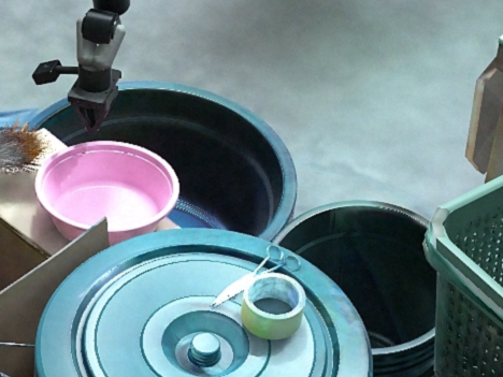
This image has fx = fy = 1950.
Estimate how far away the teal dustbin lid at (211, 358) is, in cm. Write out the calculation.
True size ≈ 50.7 cm
Edges: (35, 358), (372, 358)
Size in the image = 372 − 35 = 337 px
Distance = focal length × true size / size in the image = 1950 × 50.7 / 337 = 293.4 cm
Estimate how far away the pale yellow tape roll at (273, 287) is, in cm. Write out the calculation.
True size ≈ 10.7 cm
Edges: (266, 339), (279, 272)
Size in the image = √((279 − 266)² + (339 − 272)²) = 68 px
Distance = focal length × true size / size in the image = 1950 × 10.7 / 68 = 306.8 cm
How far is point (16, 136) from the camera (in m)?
3.394
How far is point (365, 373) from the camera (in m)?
2.906
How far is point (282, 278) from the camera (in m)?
2.961
